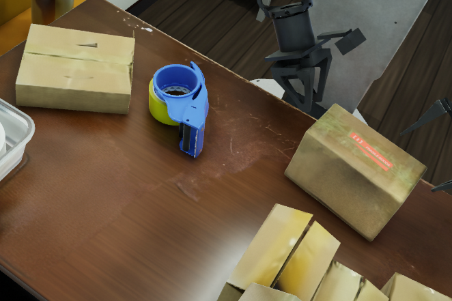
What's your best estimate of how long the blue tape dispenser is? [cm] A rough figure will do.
16
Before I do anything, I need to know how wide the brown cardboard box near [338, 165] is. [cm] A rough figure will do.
17
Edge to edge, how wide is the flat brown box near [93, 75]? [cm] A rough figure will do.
19
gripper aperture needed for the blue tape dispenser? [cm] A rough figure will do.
10
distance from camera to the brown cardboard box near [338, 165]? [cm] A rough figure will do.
86
